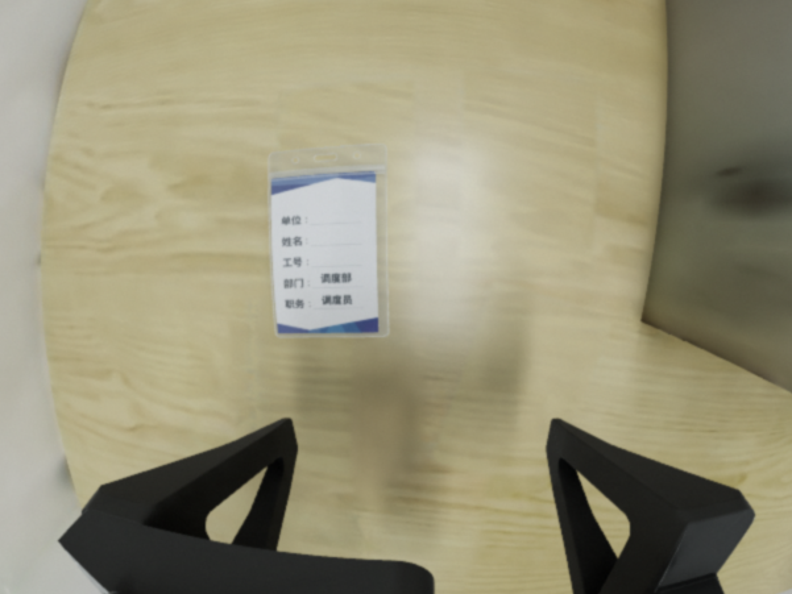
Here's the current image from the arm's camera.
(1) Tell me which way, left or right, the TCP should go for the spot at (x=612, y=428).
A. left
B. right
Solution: B.
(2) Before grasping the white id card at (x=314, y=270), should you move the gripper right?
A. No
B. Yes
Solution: A.
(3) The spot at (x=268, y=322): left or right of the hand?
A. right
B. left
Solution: B.
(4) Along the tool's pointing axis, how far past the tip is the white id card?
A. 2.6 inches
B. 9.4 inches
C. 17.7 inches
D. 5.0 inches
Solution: D.
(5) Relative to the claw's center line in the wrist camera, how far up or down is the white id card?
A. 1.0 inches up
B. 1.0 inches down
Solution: A.
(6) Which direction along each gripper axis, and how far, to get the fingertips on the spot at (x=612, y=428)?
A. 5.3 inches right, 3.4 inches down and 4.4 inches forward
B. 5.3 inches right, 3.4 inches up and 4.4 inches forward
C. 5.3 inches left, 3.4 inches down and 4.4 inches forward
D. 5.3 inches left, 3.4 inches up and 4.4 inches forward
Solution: A.
